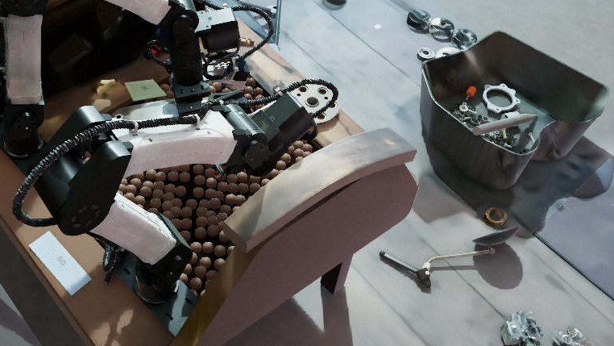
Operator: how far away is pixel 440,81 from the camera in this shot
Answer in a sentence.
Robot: In this image, the depth of pixel 440,81 is roughly 2.01 m.
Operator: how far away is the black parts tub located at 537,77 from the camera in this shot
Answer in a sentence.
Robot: In this image, the depth of the black parts tub located at 537,77 is roughly 2.05 m.
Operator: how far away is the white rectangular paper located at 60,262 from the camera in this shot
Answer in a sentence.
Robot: In this image, the depth of the white rectangular paper located at 60,262 is roughly 1.12 m.
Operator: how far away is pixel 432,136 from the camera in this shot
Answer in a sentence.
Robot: In this image, the depth of pixel 432,136 is roughly 1.94 m.
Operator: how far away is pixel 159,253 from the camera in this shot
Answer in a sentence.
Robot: In this image, the depth of pixel 159,253 is roughly 0.97 m.
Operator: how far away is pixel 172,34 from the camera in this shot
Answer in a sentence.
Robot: In this image, the depth of pixel 172,34 is roughly 1.12 m.
